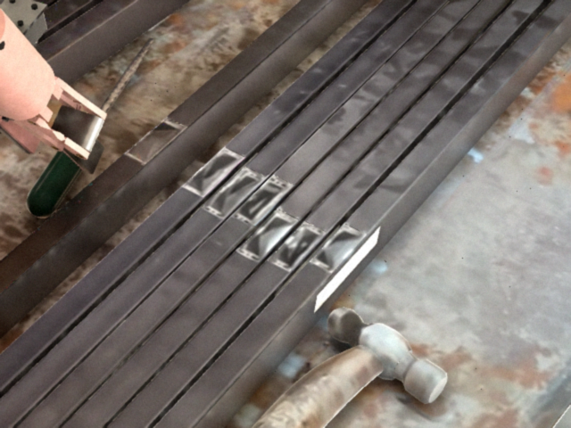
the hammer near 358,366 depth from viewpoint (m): 0.973
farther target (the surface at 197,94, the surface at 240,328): surface at 197,94
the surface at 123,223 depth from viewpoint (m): 1.069
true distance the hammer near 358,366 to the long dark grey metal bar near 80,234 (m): 0.198
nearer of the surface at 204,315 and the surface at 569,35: surface at 204,315
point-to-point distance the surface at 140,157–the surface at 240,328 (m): 0.160
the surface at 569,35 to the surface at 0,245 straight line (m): 0.505
